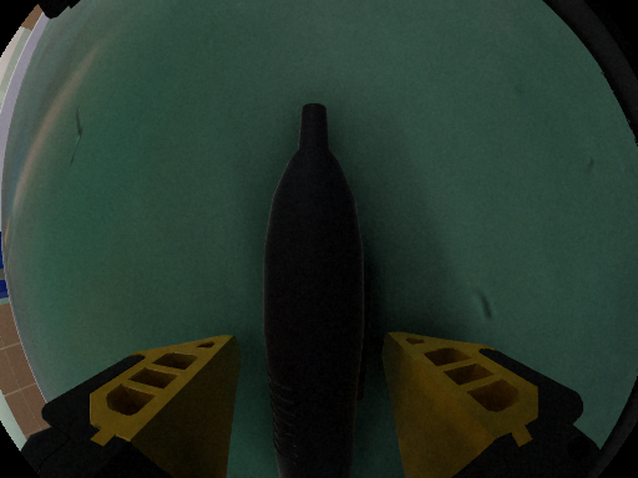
**Question:** right of the claw: the spot at pixel (173, 271)?
**Answer:** No

**Question:** In gripper-forward terms, how far away is the spot at pixel (173, 271) from the tips?
**Answer:** Roughly 34 millimetres

**Question:** Give the straight-line distance between the spot at pixel (415, 40) and the tool tip.
**Answer:** Roughly 132 millimetres

